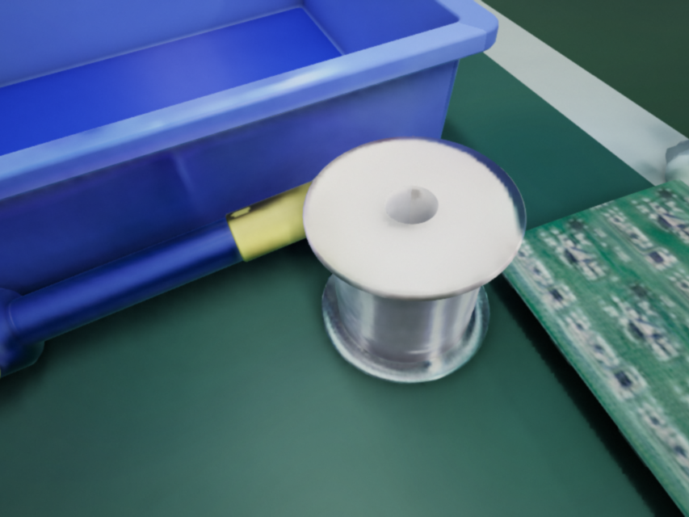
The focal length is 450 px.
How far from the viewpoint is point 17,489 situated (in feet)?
0.53

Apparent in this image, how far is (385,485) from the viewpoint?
0.512ft

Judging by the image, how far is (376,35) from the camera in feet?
0.88

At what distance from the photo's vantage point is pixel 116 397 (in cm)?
18.1

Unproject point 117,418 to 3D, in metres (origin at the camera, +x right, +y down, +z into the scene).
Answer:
(-0.089, 0.063, 0.176)

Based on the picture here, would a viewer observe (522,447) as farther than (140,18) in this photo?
No

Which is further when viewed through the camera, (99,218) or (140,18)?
(140,18)

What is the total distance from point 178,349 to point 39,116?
220mm

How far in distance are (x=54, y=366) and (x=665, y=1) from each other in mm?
488

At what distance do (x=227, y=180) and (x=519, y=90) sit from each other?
7.79 inches

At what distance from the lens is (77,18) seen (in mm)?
320

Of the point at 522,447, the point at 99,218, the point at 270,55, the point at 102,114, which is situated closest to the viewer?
the point at 522,447

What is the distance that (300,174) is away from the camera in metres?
0.22

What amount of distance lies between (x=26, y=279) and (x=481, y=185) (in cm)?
19.6

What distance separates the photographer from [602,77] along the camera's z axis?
31.2cm

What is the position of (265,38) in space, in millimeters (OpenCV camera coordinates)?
(-61, -168, 346)

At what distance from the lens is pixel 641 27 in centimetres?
34.8
